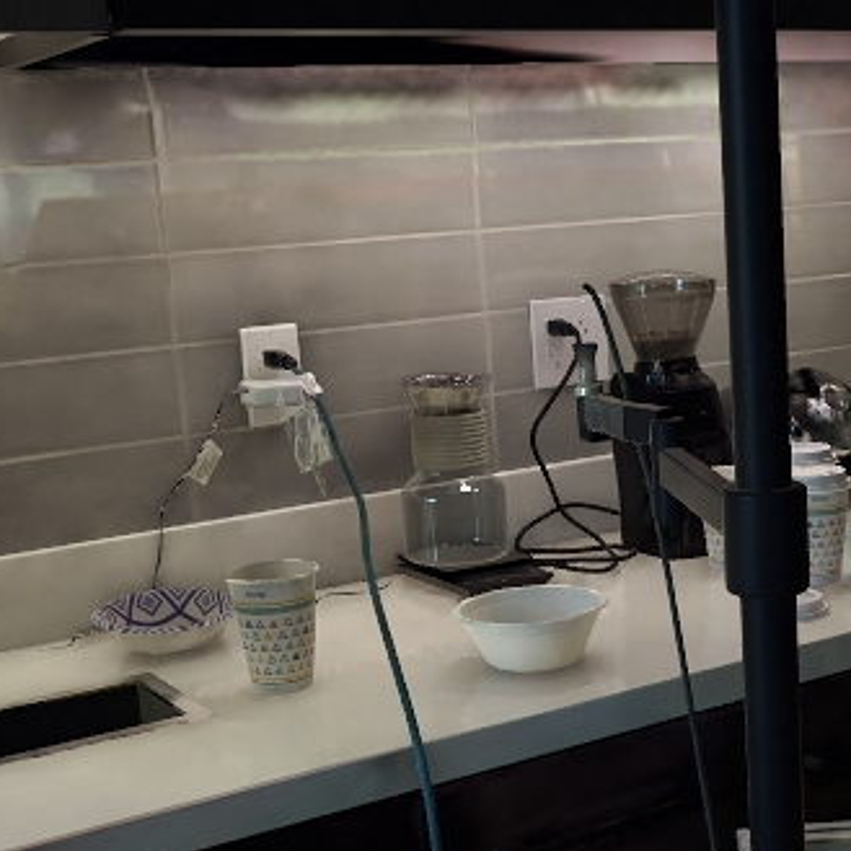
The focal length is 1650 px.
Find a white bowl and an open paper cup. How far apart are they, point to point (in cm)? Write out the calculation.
White bowl: pixel (516, 642), depth ≈ 155.6 cm
Open paper cup: pixel (290, 606), depth ≈ 153.9 cm
Gap across the image ≈ 21.2 cm
Depth gap = 155.6 - 153.9 = 1.7 cm
Straight-line distance = √(gap across the image² + depth gap²) = √(21.2² + 1.7²) = 21.3 cm
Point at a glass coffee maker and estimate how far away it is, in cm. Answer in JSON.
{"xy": [466, 523], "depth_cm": 191.9}
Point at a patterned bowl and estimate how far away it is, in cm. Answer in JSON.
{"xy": [156, 614], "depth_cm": 181.3}
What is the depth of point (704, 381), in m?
2.039
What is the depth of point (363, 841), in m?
1.381
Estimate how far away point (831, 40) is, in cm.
229.4
